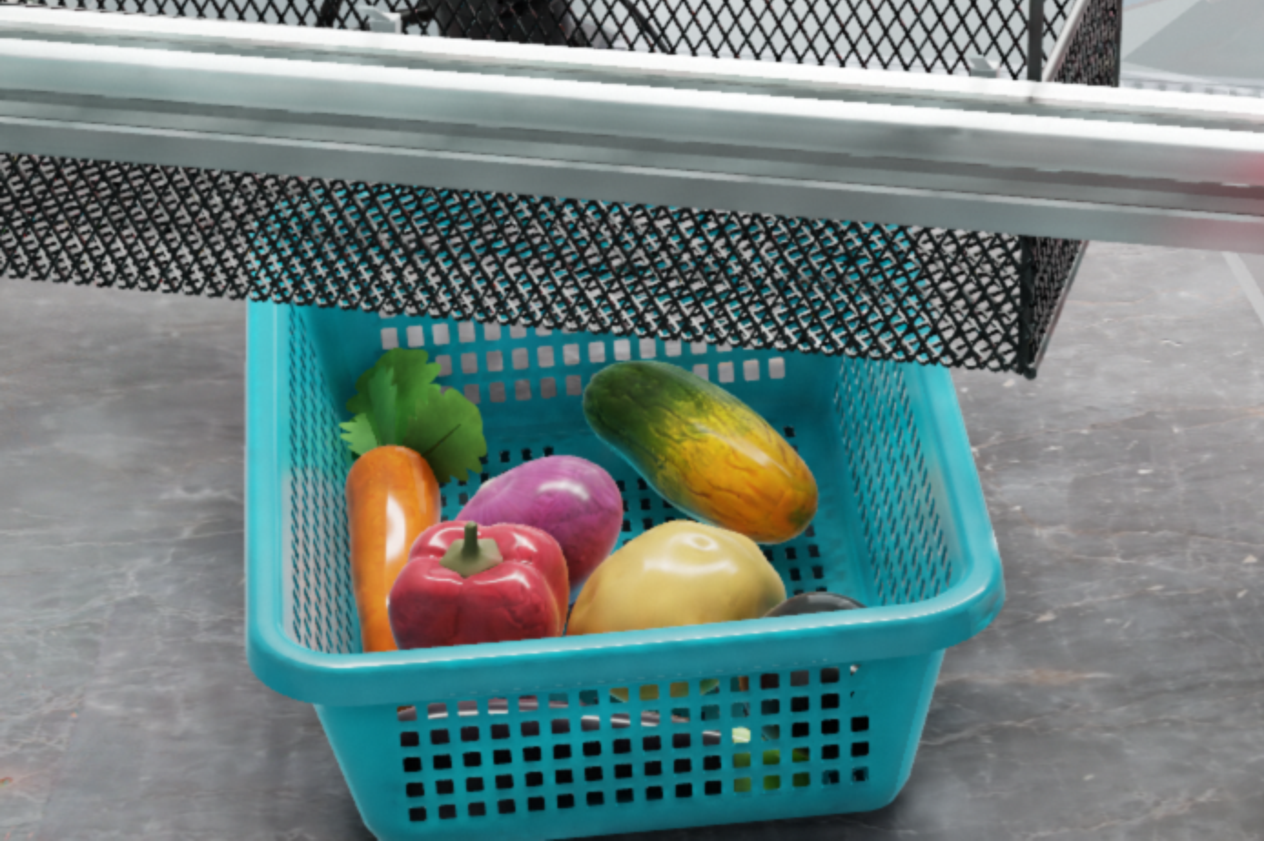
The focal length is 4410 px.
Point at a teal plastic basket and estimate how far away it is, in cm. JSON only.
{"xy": [370, 741], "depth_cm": 152.6}
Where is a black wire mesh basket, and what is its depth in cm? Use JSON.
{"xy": [1046, 299], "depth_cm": 118.9}
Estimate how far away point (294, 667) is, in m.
1.49
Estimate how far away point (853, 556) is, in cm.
171.4
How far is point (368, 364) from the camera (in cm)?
179.7
